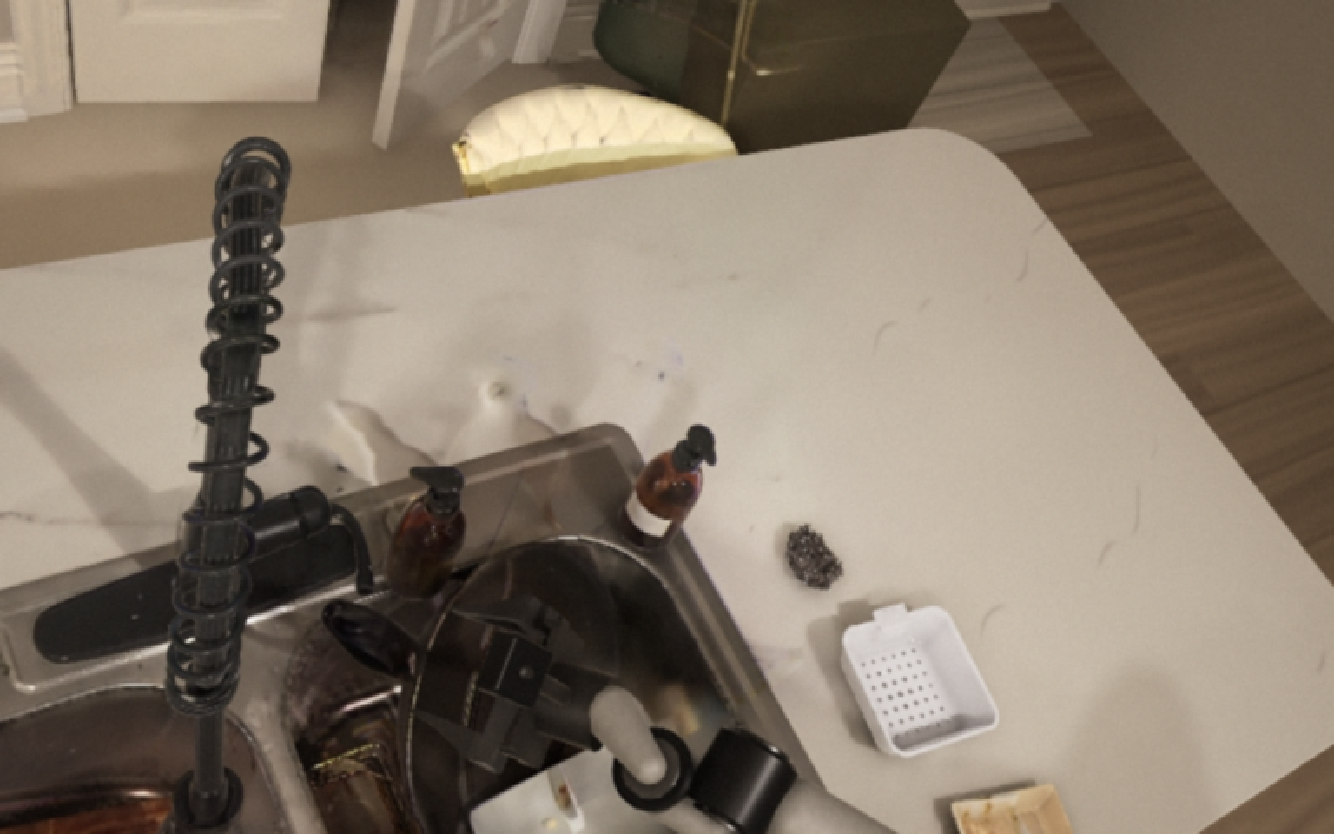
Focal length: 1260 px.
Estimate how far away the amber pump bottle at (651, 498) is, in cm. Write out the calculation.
Physical size: about 5.6 cm
Edges: (632, 487), (685, 518)
Size in the image = sqrt((685 - 632)^2 + (518 - 487)^2) = 61 px
Distance from the camera = focal length * physical size / size in the image = 1260 * 5.6 / 61 = 115.7 cm
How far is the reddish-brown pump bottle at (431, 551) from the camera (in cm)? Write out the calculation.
Physical size: about 5.5 cm
Edges: (391, 538), (456, 560)
Size in the image = sqrt((456 - 391)^2 + (560 - 538)^2) = 69 px
Distance from the camera = focal length * physical size / size in the image = 1260 * 5.5 / 69 = 100.4 cm
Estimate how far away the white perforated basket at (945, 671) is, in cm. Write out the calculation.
Physical size: about 13.4 cm
Edges: (883, 608), (945, 745)
Size in the image = sqrt((945 - 883)^2 + (745 - 608)^2) = 150 px
Distance from the camera = focal length * physical size / size in the image = 1260 * 13.4 / 150 = 112.6 cm
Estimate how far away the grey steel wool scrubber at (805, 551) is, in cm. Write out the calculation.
Physical size: about 6.4 cm
Edges: (791, 531), (830, 585)
Size in the image = sqrt((830 - 791)^2 + (585 - 531)^2) = 67 px
Distance from the camera = focal length * physical size / size in the image = 1260 * 6.4 / 67 = 120.4 cm
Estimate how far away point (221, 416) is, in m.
0.474
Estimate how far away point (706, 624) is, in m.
1.153
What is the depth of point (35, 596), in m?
0.972
